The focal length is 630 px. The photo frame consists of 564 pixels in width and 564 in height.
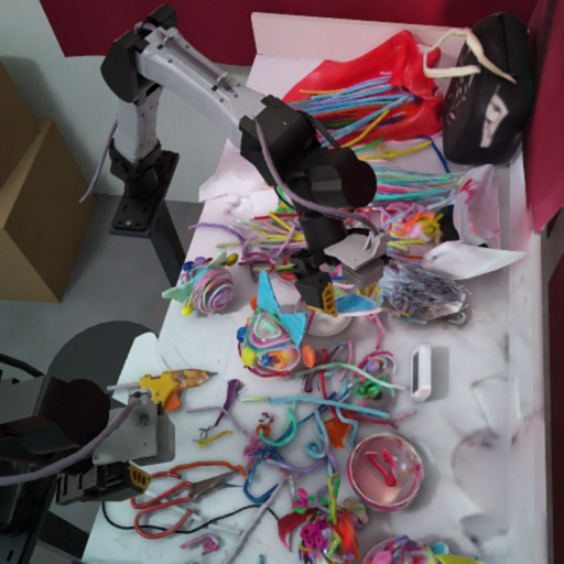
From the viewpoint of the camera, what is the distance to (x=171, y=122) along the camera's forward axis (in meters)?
1.89

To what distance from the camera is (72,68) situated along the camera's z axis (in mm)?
1782

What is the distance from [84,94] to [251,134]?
4.194ft

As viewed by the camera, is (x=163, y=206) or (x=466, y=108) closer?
(x=466, y=108)

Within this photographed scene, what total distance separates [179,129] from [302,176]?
1203mm

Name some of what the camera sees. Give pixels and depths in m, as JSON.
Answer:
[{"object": "red handled scissors", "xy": [204, 487], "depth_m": 0.911}, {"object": "white rectangular block", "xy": [422, 368], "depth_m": 0.951}, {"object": "orange scrap", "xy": [334, 431], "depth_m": 0.948}, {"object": "black bag", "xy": [488, 123], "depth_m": 1.098}, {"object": "red plastic bag", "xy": [404, 49], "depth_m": 1.291}]

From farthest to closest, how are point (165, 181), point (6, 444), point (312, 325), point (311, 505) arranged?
point (165, 181) > point (312, 325) > point (311, 505) > point (6, 444)

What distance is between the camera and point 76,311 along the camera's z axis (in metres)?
2.00

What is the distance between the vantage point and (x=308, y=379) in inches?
39.07

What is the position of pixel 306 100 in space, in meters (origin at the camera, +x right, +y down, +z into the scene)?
(0.048, -0.354, 1.232)

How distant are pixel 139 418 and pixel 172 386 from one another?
377 mm

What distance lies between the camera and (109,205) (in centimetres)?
223.0

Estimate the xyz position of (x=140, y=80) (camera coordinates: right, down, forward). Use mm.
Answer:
(-194, -275, 863)

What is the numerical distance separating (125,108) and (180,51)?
0.21m

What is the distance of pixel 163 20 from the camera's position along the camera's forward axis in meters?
0.81

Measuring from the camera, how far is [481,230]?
1013 millimetres

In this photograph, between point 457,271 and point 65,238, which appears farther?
point 65,238

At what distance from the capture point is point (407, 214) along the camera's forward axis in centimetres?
110.2
